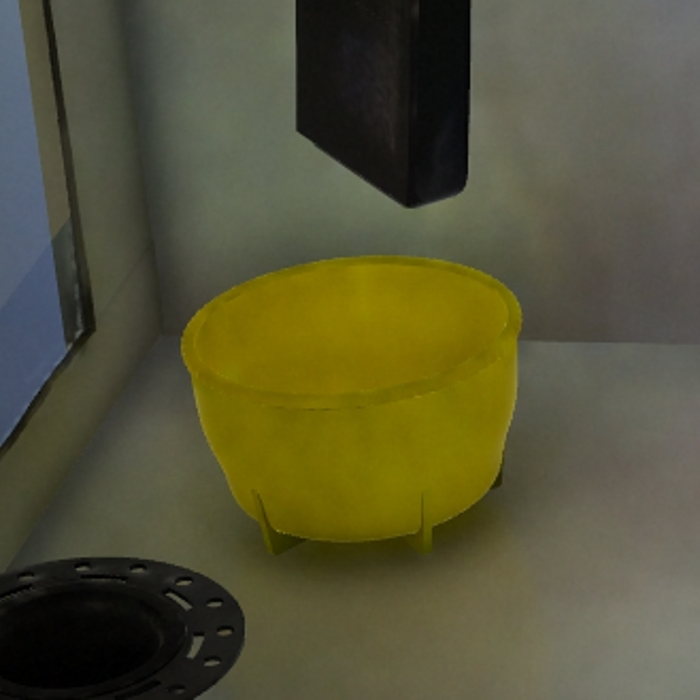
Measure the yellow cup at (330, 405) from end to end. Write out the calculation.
Actual span ≈ 5.4 cm
Edges: (195, 405), (514, 405)
Span in pixels = 514 − 195 = 319 px
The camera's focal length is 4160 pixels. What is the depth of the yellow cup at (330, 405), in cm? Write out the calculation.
Depth = focal length × actual span / span in pixels = 4160 × 5.4 / 319 = 70.4 cm
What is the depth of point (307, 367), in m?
0.747
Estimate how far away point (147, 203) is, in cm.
79.5
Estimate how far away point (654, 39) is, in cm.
75.7
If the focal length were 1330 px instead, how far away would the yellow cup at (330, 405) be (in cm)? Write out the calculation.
Depth = focal length × actual span / span in pixels = 1330 × 5.4 / 319 = 22.5 cm
